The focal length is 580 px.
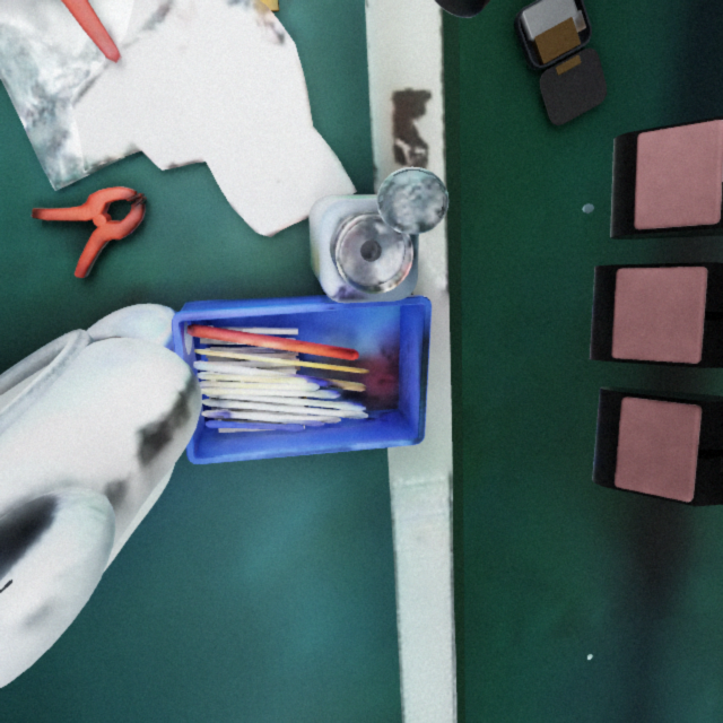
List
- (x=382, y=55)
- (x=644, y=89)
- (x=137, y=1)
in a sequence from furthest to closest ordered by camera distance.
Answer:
(x=644, y=89) → (x=382, y=55) → (x=137, y=1)

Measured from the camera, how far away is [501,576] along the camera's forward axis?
450 mm

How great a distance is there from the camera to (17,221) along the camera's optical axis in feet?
1.071

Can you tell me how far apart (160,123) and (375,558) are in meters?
0.320

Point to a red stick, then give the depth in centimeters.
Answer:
(346, 351), 35.2 centimeters

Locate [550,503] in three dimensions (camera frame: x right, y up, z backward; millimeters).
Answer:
(142, -107, -438)

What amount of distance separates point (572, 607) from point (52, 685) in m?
0.396

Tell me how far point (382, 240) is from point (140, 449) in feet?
0.462

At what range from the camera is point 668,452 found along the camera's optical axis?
0.143 m

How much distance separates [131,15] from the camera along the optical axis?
30.4 cm

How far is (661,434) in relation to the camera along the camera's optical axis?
144mm

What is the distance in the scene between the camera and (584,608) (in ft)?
1.551

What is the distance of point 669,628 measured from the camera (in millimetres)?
494

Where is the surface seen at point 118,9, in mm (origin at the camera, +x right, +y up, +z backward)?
(-127, 184, -304)

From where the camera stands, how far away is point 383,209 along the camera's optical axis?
10.33 inches

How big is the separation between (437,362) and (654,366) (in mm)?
162

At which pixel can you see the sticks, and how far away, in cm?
[282,402], 34.5 cm

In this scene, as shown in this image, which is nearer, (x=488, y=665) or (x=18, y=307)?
(x=18, y=307)

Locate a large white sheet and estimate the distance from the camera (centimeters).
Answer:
[190, 76], 31.5 centimeters

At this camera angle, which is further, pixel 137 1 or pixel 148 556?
pixel 148 556

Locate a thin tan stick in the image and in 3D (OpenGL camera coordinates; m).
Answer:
(270, 359), at (-0.053, 0.001, -0.340)
